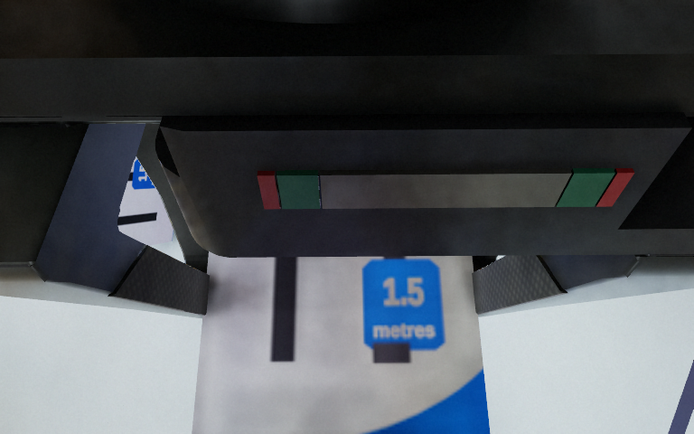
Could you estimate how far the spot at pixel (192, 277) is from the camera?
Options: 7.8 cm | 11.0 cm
11.0 cm
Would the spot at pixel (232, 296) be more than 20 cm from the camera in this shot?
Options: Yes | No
No
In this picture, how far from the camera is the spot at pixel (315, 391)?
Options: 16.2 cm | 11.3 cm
11.3 cm
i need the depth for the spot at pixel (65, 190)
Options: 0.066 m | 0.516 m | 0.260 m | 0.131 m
0.066 m
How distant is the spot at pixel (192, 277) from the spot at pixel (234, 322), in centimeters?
1.6 cm.
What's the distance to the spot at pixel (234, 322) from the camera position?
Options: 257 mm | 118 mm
118 mm
